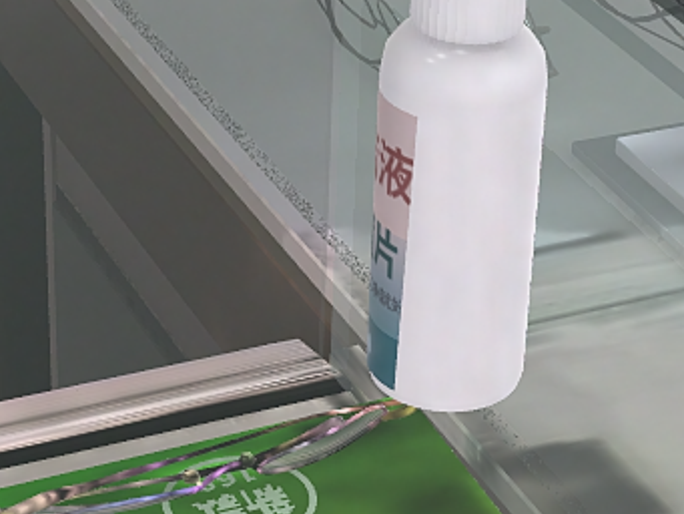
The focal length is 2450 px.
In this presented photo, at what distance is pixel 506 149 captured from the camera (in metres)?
0.447

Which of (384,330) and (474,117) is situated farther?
(384,330)

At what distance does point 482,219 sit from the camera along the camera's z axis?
1.485 feet

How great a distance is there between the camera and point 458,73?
440mm

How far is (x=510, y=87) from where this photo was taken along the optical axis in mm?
442

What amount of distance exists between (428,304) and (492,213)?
0.022 m

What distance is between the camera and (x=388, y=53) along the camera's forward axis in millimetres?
449

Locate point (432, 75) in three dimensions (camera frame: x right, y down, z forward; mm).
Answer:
(16, -33, 441)

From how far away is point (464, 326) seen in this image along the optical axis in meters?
0.464

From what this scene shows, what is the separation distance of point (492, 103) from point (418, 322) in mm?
48

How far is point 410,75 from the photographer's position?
17.43 inches

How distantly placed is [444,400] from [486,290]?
2.5 centimetres

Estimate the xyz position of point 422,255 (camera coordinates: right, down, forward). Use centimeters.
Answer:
(1.5, 0.0, 45.8)

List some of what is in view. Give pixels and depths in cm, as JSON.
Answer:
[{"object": "white spray bottle", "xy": [454, 334], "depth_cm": 46.4}]

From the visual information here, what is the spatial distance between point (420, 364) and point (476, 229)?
0.032 meters

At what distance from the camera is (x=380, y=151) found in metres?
0.457

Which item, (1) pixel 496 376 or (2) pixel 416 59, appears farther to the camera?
(1) pixel 496 376
